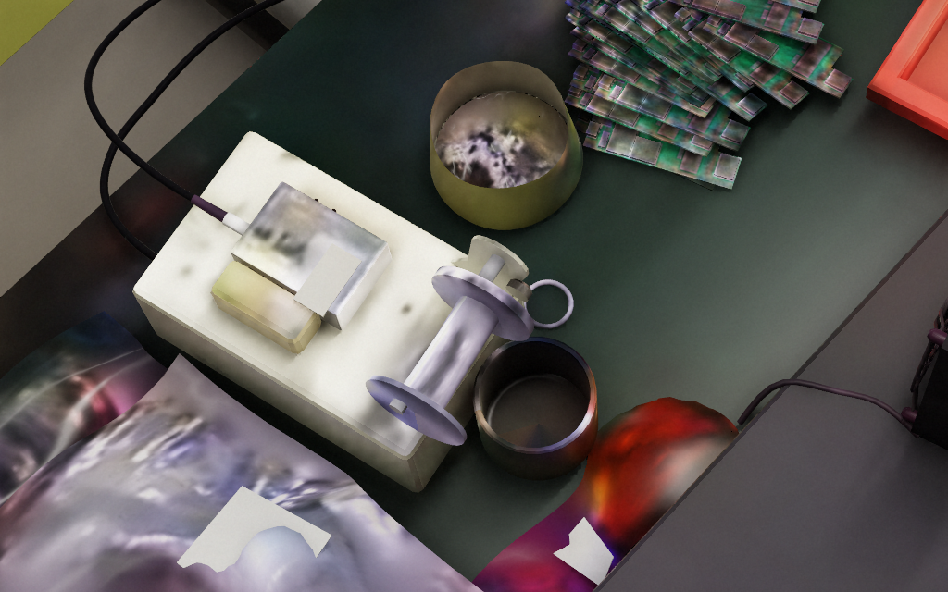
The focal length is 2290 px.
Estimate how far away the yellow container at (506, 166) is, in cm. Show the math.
Physical span: about 9.0 cm
Opposite edges: (506, 61), (506, 230)
Span in the image = 230 - 61 = 169 px
Depth = focal length * physical span / span in the image = 2290 * 9.0 / 169 = 122.0 cm
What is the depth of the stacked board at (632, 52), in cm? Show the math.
Physical span: about 8.4 cm
Opposite edges: (568, 13), (695, 91)
Span in the image = sqrt((695 - 568)^2 + (91 - 13)^2) = 149 px
Depth = focal length * physical span / span in the image = 2290 * 8.4 / 149 = 129.1 cm
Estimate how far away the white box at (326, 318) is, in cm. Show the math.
Physical span: about 11.7 cm
Opposite edges: (273, 406), (393, 211)
Span in the image = sqrt((393 - 273)^2 + (406 - 211)^2) = 229 px
Depth = focal length * physical span / span in the image = 2290 * 11.7 / 229 = 117.0 cm
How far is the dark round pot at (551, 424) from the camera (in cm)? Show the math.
Physical span: about 6.1 cm
Opposite edges: (476, 422), (597, 395)
Span in the image = sqrt((597 - 476)^2 + (422 - 395)^2) = 124 px
Depth = focal length * physical span / span in the image = 2290 * 6.1 / 124 = 112.7 cm
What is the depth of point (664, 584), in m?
1.13
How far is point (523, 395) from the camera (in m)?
1.19
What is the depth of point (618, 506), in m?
1.16
